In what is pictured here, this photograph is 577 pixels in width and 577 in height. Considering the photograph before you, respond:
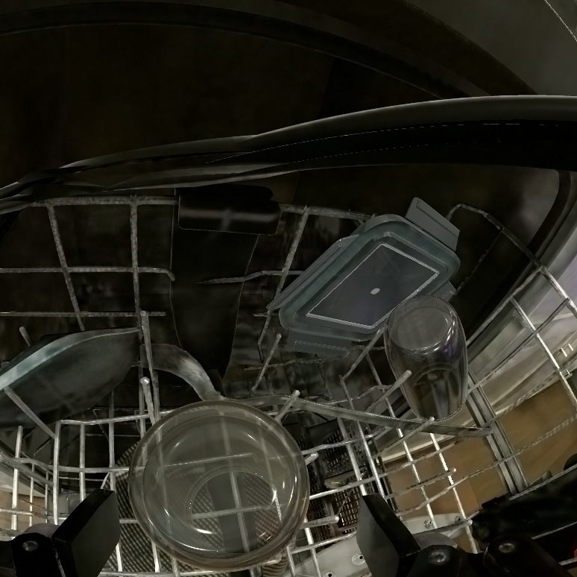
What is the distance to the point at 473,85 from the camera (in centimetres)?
12.0

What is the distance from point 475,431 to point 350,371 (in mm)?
135

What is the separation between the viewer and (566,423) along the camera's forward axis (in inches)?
7.05

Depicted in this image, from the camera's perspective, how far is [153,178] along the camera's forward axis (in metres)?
0.052

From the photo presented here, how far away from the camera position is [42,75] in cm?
32.9

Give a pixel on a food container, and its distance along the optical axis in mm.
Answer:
(368,262), 250 mm

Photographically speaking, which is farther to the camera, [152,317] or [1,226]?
[152,317]

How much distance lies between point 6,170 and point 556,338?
0.930 meters

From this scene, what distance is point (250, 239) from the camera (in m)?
0.228

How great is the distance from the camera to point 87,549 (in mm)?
59

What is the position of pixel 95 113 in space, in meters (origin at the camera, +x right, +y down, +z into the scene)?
(-0.385, -0.359, 0.503)

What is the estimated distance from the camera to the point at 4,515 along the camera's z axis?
1.362 feet

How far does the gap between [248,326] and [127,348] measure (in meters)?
0.696

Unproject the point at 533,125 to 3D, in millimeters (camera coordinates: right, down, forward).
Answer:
(24, -15, 22)

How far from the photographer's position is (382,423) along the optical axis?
0.242 m

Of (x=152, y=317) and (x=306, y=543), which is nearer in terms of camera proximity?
(x=306, y=543)

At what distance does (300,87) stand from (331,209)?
1.740 ft

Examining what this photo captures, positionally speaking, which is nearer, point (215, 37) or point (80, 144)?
point (215, 37)
